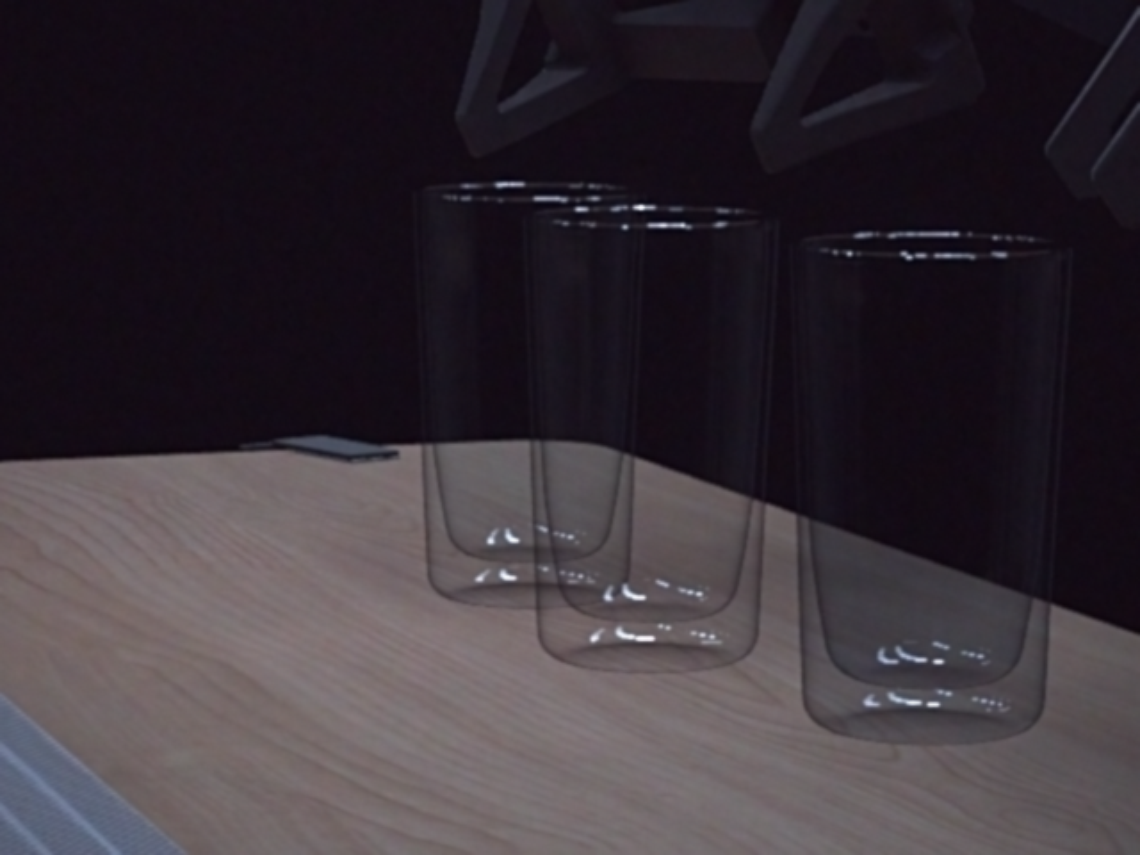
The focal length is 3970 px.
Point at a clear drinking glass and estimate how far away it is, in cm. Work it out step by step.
Position in the image: (652, 508)
Edge pixels: (529, 439), (767, 439)
Size in the image = 767 - 529 = 238 px
Physical size ≈ 5.8 cm
Depth = focal length · physical size / size in the image = 3970 · 5.8 / 238 = 96.7 cm
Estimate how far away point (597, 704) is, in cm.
93.1
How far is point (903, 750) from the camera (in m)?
0.879
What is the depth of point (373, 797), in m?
0.830
